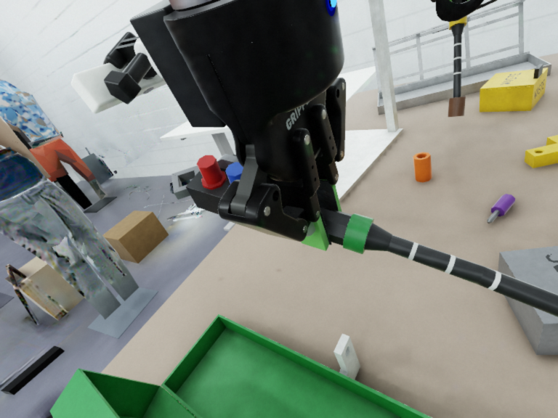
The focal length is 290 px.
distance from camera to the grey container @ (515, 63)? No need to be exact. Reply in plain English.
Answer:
About 80 cm from the camera.
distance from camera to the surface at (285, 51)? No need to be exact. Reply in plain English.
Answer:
About 11 cm from the camera.
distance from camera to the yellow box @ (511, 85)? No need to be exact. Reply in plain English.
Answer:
About 60 cm from the camera.
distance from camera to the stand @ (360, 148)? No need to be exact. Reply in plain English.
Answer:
About 70 cm from the camera.
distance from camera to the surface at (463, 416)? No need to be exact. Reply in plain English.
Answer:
About 24 cm from the camera.
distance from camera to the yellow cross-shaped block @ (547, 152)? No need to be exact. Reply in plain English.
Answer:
About 44 cm from the camera.
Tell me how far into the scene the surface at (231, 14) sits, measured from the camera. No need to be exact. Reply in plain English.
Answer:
It's about 10 cm away.
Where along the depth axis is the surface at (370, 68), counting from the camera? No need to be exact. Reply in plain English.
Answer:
It's roughly 157 cm from the lens.
